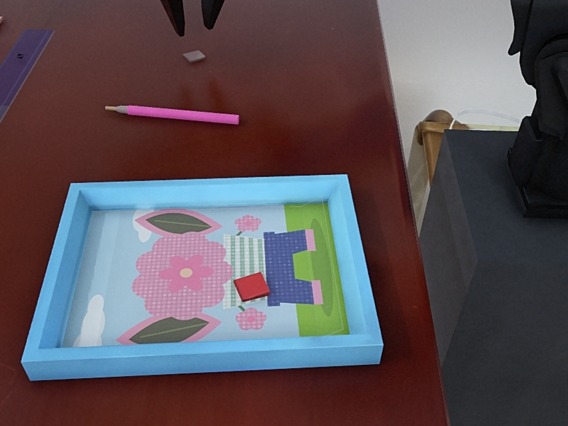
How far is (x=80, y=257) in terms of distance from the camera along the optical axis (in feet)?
1.239

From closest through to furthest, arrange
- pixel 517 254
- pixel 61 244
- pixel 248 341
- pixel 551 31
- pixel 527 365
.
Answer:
pixel 248 341 < pixel 551 31 < pixel 61 244 < pixel 517 254 < pixel 527 365

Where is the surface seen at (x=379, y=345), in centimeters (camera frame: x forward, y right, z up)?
(32.2, 5.0, -6.8)

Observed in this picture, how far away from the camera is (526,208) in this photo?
0.416m

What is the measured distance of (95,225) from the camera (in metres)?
0.403

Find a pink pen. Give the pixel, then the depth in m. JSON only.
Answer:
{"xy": [227, 120], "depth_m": 0.487}

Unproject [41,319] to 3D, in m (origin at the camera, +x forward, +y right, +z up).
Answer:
(0.330, -0.129, -0.057)

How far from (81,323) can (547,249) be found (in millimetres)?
290

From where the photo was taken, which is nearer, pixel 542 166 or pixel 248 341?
pixel 248 341

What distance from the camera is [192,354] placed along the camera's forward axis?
0.317 metres

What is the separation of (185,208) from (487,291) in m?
0.209

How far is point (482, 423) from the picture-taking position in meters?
0.534

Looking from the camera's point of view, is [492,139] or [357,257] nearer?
[357,257]

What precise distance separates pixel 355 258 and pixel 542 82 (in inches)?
5.78

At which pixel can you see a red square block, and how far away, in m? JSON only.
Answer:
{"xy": [250, 291], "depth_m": 0.362}

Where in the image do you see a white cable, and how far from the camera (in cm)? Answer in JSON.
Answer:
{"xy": [499, 115], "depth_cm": 110.2}

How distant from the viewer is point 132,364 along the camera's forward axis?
320mm

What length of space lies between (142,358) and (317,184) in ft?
0.541

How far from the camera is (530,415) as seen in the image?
0.523 metres

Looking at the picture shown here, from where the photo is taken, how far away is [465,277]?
41.9 cm
